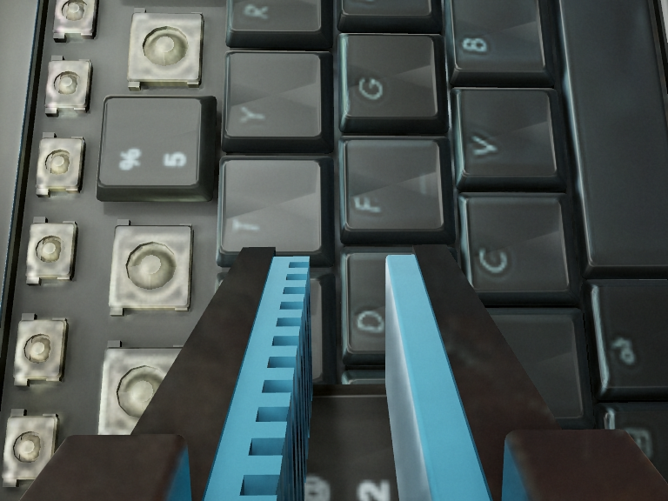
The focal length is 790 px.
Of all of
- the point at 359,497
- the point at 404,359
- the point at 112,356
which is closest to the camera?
the point at 404,359

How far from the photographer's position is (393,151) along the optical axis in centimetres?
12.4

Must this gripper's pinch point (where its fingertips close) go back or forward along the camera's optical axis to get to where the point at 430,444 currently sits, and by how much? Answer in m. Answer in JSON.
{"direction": "back", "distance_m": 0.041}

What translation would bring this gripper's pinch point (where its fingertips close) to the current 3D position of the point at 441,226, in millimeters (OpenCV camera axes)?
(15, -11, 33)

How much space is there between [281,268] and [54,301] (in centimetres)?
5.4

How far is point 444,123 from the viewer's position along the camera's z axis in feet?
0.42

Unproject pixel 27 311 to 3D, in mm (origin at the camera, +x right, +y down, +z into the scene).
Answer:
(-46, 9, 118)

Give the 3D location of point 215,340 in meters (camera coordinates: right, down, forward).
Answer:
(-0.009, 0.007, 0.061)

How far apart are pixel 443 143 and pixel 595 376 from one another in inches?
1.67

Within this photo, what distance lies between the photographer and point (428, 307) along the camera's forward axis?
0.227 ft

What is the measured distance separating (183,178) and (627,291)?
0.228 ft

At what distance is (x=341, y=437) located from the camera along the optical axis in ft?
0.29

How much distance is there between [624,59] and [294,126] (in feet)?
0.18

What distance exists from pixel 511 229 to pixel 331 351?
3.4 centimetres

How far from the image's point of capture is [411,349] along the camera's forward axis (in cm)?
6.0

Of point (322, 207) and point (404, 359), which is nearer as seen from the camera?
point (404, 359)

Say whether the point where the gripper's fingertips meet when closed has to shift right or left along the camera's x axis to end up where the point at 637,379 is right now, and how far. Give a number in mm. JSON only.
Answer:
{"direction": "right", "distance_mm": 43}

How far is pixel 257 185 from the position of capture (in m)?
0.12

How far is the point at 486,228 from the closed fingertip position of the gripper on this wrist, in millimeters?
42

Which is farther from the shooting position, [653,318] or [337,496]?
[653,318]

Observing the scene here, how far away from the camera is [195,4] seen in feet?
0.45

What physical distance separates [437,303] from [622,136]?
73 millimetres

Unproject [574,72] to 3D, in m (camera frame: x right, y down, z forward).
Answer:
(0.040, -0.029, 0.130)

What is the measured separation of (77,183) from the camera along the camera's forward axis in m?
0.12

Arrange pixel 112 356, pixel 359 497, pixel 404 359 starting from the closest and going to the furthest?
pixel 404 359
pixel 359 497
pixel 112 356

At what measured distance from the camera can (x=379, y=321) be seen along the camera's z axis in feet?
0.38
